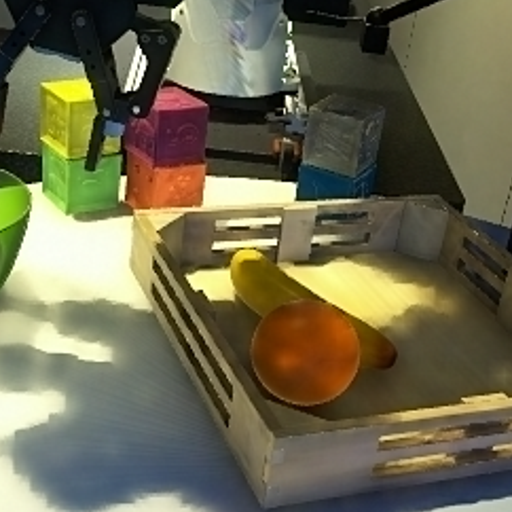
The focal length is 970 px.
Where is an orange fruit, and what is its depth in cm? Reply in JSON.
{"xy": [320, 339], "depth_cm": 60.8}
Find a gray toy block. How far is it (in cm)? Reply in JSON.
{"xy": [333, 128], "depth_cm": 86.5}
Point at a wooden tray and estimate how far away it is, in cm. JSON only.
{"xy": [460, 339], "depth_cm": 74.3}
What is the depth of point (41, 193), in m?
0.912
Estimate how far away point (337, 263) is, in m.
0.837
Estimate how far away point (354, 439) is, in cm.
55.2
